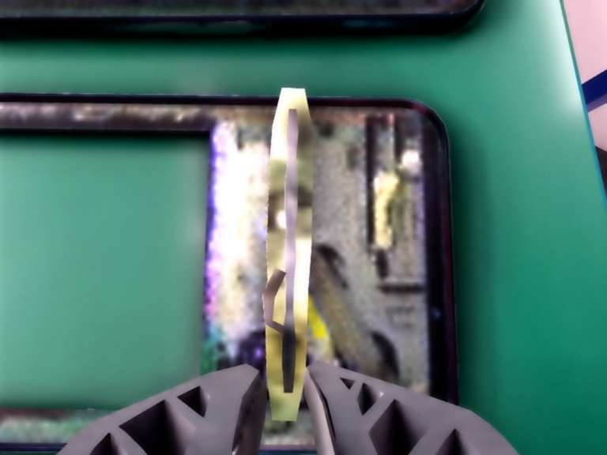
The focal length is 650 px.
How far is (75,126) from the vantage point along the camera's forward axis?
152 millimetres

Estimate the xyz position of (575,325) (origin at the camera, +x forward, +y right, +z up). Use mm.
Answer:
(150, 63, -23)

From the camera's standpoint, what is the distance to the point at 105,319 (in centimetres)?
14.9

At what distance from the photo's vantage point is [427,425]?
90mm

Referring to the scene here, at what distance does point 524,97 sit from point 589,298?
52 millimetres

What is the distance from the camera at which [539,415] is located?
146mm

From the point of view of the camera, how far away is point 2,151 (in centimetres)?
15.8

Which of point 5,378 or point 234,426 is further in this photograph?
point 5,378

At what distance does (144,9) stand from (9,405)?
0.10 metres

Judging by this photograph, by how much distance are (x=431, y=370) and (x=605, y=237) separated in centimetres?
5.5

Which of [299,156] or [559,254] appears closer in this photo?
[299,156]

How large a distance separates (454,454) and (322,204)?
2.90 inches

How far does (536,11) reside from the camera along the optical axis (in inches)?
6.58

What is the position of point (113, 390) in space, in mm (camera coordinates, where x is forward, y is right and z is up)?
(146, -43, -37)

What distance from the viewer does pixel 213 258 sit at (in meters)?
0.14

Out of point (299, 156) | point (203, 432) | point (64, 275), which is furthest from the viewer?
point (64, 275)

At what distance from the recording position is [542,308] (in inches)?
5.95
